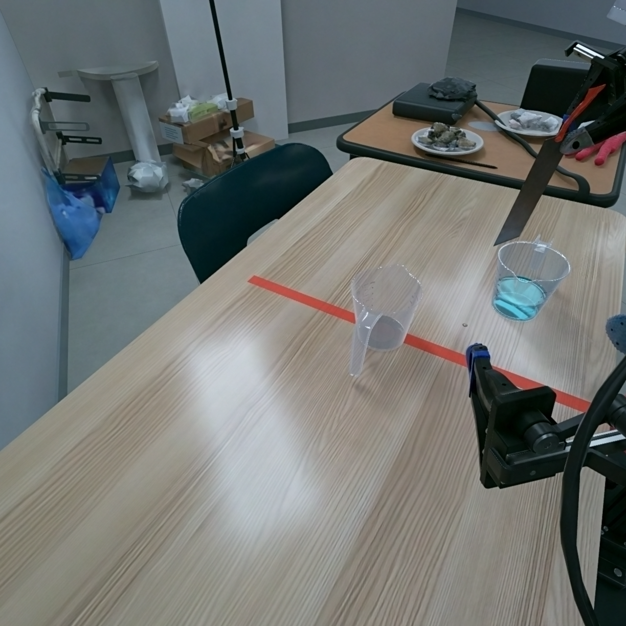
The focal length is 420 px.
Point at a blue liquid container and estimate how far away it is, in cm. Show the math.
Location: (521, 290)
Edge pixels: (495, 311), (548, 243)
Size in pixels = √((548 - 495)² + (311 - 243)²) = 86 px
Actual size ≈ 12.8 cm
Depth = focal length × actual size / size in pixels = 420 × 12.8 / 86 = 62.5 cm
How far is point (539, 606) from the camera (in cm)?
36.9
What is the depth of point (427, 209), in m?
0.864
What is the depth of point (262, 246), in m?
0.778
